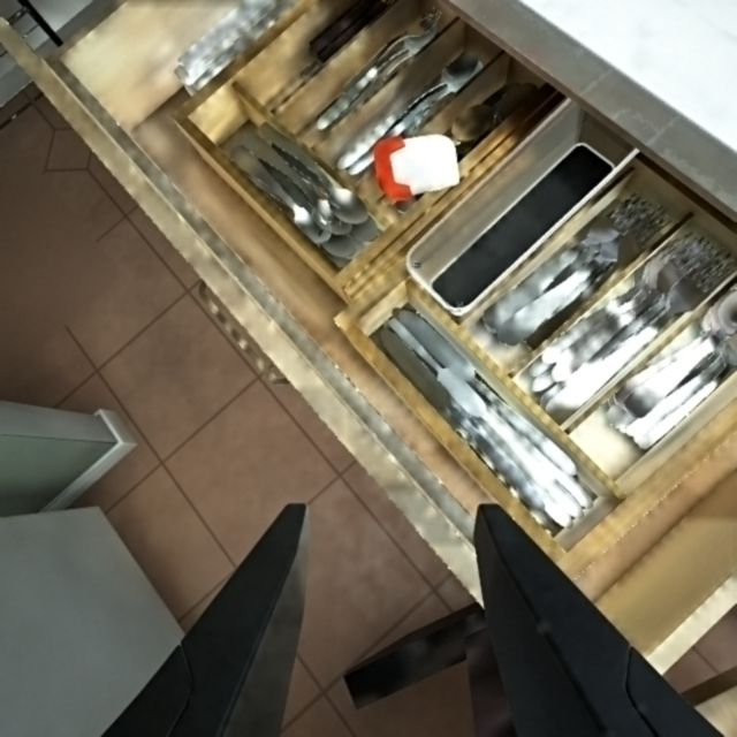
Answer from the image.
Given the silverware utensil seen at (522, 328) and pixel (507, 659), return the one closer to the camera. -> That would be pixel (507, 659).
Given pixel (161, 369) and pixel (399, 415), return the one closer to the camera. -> That would be pixel (399, 415).
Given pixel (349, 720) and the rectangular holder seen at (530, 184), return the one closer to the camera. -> That would be the rectangular holder seen at (530, 184).
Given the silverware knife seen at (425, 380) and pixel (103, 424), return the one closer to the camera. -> That would be the silverware knife seen at (425, 380).
